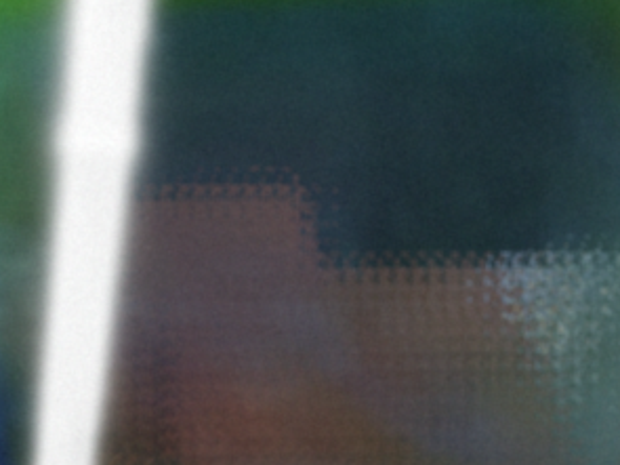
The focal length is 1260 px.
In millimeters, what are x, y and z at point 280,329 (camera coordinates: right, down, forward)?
(-2, 8, 109)

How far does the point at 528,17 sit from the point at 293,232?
2.6cm

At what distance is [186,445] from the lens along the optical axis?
117 mm

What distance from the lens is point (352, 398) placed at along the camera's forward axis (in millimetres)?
113

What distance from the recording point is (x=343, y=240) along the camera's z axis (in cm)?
10.3

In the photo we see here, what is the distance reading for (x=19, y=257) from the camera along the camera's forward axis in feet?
0.344

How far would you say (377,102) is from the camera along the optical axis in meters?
0.096

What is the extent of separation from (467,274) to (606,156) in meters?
0.015

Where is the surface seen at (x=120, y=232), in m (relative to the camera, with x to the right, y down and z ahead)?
(-0.015, 0.000, 0.103)

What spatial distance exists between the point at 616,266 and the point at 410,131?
0.072 ft

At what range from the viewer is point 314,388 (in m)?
0.112

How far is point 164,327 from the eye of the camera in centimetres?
10.9

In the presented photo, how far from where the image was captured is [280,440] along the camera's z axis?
0.116 meters
